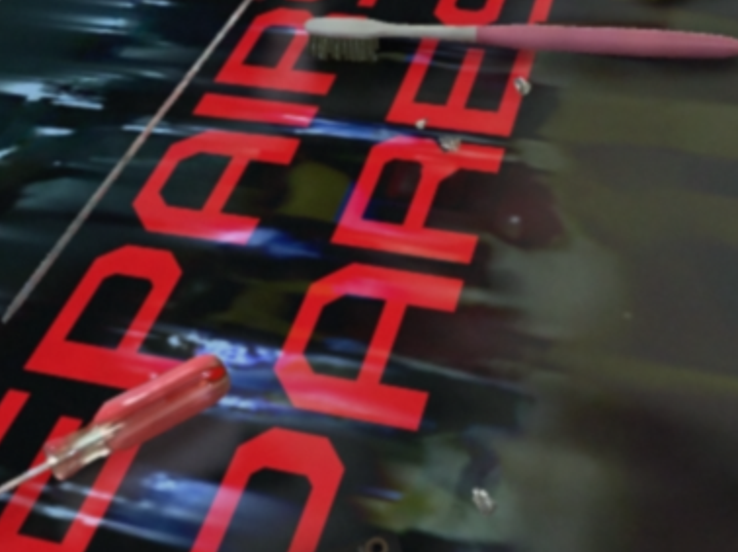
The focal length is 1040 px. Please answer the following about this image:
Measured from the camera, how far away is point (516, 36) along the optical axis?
0.418 meters

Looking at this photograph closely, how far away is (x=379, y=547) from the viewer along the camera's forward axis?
28.4cm

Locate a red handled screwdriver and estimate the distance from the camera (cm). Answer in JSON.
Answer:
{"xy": [141, 414], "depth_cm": 31.0}

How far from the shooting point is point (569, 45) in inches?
16.39

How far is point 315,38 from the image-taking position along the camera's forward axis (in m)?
0.433
